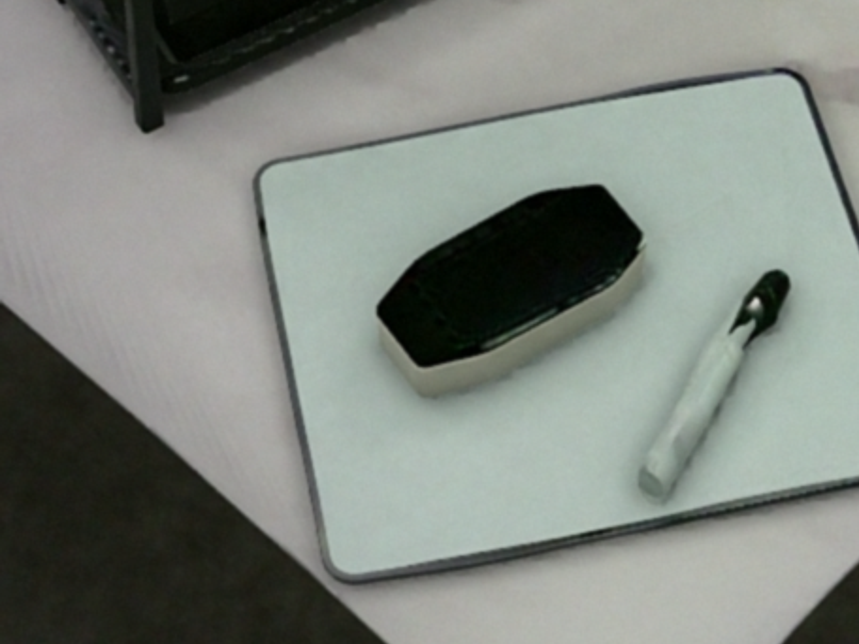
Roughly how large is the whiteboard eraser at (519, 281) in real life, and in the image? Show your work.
Physical size: about 11.9 cm
Endpoints: (387, 355), (630, 220)
Size in pixels = sqrt((630 - 387)^2 + (355 - 220)^2) = 278 px
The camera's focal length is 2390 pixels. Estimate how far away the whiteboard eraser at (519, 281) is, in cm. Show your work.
Distance from the camera = focal length * physical size / size in pixels = 2390 * 11.9 / 278 = 102.3 cm
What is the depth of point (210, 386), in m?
1.00
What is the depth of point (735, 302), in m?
1.04
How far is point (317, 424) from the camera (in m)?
0.98
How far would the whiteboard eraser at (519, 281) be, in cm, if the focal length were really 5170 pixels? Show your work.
Distance from the camera = focal length * physical size / size in pixels = 5170 * 11.9 / 278 = 221.3 cm
